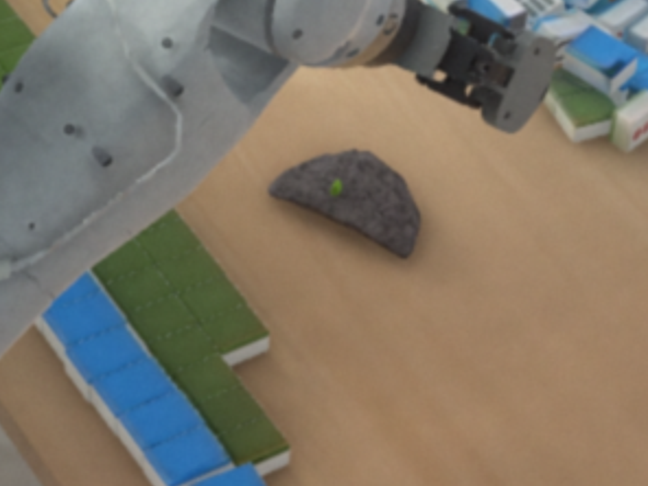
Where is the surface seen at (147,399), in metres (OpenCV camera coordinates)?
(-0.107, 0.095, 1.474)

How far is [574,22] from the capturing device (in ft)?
5.630

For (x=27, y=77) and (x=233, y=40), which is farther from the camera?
(x=233, y=40)

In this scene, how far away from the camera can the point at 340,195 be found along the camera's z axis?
1.613 meters

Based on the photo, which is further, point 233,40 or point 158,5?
point 233,40

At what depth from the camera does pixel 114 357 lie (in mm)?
1495

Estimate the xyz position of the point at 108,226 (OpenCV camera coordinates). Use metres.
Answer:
(-0.105, -0.008, 1.190)

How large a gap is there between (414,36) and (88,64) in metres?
0.233

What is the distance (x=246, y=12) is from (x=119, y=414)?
0.356 m

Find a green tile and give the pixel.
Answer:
[156, 287]

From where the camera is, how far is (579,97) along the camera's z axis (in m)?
1.697

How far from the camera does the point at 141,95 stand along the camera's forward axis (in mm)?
1162

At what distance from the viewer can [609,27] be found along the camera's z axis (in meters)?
1.737

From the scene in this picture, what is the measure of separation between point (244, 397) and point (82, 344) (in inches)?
4.20

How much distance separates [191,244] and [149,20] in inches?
16.42

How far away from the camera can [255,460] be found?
1.450 m

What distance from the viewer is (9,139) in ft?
3.844

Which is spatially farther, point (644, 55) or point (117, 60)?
point (644, 55)
